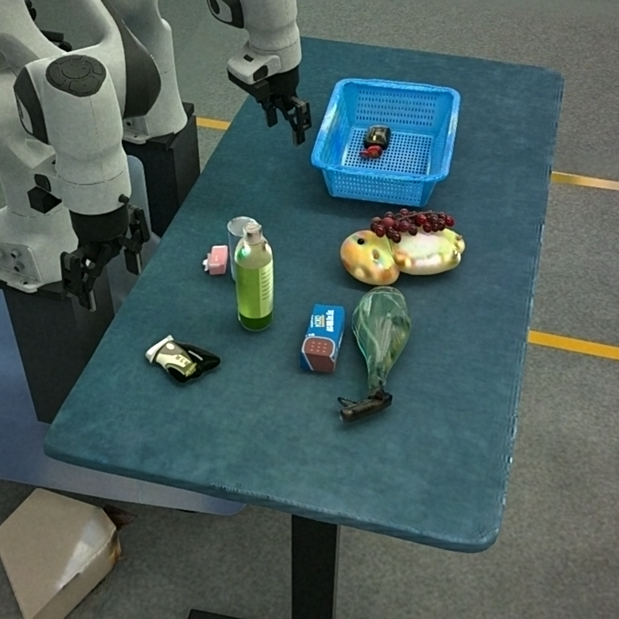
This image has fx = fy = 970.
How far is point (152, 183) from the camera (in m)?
2.177
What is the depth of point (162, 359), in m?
1.601
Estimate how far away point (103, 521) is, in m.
2.126
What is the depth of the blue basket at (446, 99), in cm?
191.1
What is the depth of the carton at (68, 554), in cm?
215.2
